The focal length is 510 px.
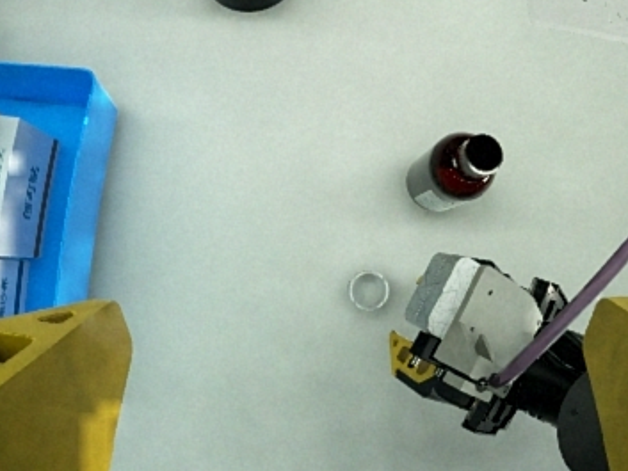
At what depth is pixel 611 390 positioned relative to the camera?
82 millimetres

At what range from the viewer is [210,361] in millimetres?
388

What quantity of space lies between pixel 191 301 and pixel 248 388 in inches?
3.24

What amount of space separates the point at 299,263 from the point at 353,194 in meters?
0.07

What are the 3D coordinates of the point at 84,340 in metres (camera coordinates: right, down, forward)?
(-0.039, 0.018, 0.079)

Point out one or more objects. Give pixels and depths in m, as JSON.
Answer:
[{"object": "white power strip", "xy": [609, 16], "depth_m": 0.424}, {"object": "dark brown medicine bottle", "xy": [431, 182], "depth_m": 0.333}]

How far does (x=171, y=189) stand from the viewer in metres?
0.39

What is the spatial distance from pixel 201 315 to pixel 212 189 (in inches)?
3.95

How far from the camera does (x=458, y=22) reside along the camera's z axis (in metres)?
0.41

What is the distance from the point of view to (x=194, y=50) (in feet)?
1.32

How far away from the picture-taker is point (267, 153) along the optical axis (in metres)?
0.40

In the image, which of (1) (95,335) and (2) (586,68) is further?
(2) (586,68)

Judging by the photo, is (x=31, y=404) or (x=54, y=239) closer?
(x=31, y=404)

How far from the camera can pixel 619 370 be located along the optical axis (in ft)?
0.26

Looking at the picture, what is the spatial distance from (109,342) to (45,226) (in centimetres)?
34.7

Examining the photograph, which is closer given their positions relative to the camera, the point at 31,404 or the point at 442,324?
the point at 31,404

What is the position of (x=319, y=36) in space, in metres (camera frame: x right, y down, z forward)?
(0.004, -0.170, 0.407)

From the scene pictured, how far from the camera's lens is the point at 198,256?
1.287 feet
